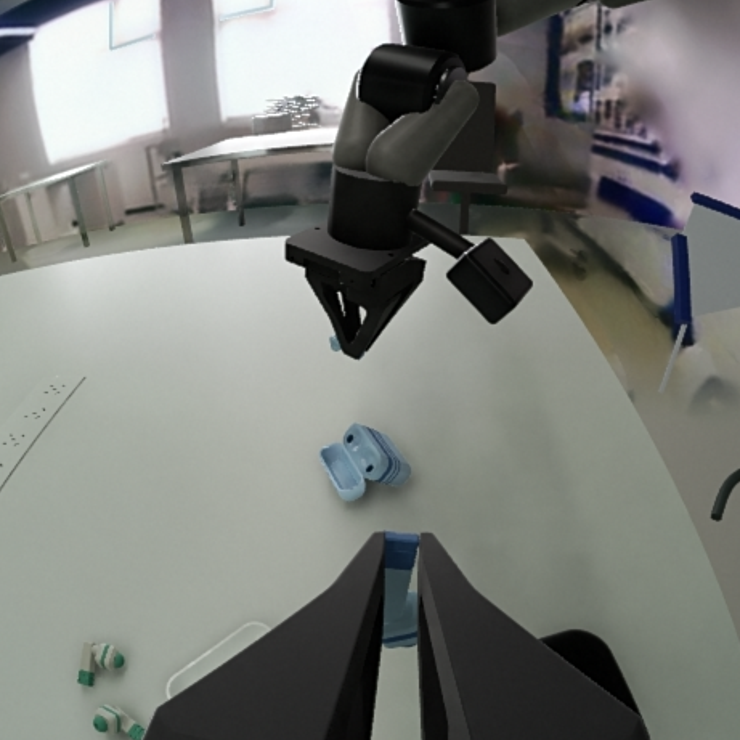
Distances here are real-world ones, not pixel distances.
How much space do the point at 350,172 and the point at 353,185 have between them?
0.01 meters

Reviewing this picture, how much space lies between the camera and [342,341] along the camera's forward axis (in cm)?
35.3

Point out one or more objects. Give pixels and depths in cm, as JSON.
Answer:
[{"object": "small white earbud", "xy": [117, 718], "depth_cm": 16.4}, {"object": "light blue earbud case", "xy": [347, 472], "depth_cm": 32.2}]

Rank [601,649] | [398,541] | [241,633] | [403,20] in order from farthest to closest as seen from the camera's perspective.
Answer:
[403,20], [241,633], [601,649], [398,541]

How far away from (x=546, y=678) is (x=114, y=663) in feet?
0.84

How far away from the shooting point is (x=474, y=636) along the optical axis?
0.179ft

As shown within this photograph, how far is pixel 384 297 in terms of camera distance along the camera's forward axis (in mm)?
286

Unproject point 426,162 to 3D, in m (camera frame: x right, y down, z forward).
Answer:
(0.032, -0.121, 0.254)

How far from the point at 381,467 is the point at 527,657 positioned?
249 mm

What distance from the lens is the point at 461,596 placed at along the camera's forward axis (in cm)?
6.8

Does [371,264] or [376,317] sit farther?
[376,317]

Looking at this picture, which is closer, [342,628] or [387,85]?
[342,628]

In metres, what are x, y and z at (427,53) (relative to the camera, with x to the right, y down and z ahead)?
(0.033, -0.187, 0.231)

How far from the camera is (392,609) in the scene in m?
0.10

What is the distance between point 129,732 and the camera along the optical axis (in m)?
0.16

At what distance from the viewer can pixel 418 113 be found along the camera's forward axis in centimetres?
24.4

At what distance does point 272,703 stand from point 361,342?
306mm

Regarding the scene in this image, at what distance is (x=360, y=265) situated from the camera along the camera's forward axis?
0.26 meters
